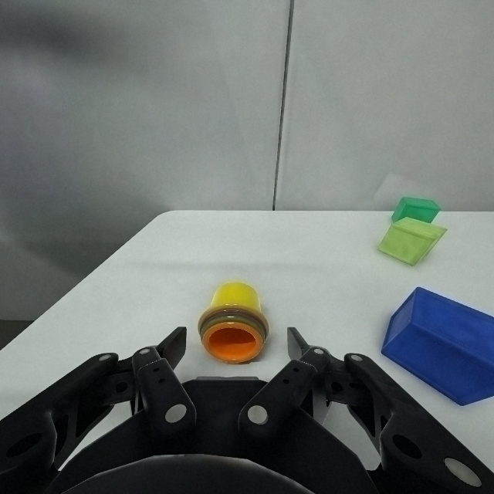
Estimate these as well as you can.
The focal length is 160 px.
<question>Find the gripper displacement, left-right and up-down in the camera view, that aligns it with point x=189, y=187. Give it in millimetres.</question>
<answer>Left 145 mm, then up 262 mm</answer>
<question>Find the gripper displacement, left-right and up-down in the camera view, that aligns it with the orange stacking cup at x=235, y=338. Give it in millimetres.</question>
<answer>Left 2 mm, then down 12 mm</answer>
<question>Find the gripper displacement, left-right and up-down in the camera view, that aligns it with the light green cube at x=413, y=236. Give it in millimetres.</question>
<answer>Right 265 mm, then up 103 mm</answer>
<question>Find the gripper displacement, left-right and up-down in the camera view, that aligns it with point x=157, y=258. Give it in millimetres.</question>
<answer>Left 148 mm, then up 70 mm</answer>
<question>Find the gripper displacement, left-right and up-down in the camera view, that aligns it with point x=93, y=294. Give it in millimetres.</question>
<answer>Left 201 mm, then up 20 mm</answer>
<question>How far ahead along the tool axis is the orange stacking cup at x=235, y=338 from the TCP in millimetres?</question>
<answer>13 mm</answer>
